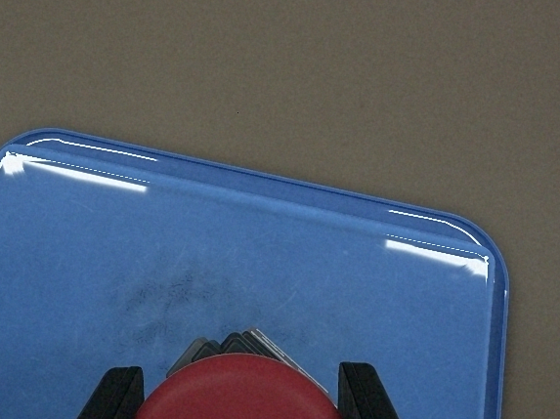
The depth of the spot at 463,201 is 0.289 meters.
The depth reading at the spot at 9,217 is 0.233 meters.
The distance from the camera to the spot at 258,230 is 0.240 meters.
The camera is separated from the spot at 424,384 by 0.228 meters.
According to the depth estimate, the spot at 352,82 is 0.304 meters from the camera.
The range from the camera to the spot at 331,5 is 0.317 meters.
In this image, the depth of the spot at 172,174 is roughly 0.277 meters.
